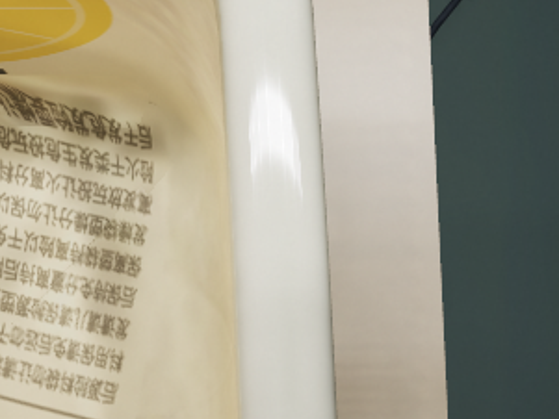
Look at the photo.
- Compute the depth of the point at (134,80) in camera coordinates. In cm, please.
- 19.7 centimeters
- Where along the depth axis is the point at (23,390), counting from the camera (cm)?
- 22.7 centimeters
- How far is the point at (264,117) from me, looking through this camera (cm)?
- 8.8 centimeters
